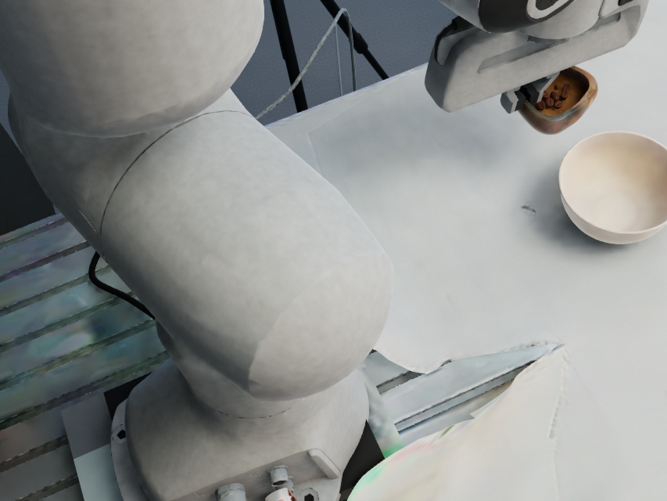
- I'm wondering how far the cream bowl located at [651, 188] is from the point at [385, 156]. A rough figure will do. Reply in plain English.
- Straight-line distance, the point at [385, 156] to the cream bowl located at [651, 188]: 0.27 m.
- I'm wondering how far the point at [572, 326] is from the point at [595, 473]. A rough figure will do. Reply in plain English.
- Straight-line distance, the point at [595, 473] to the point at [572, 326]: 0.14 m.
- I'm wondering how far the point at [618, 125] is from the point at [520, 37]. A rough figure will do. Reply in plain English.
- Straight-line distance, the point at [520, 37] to the point at [618, 125]: 0.27 m.
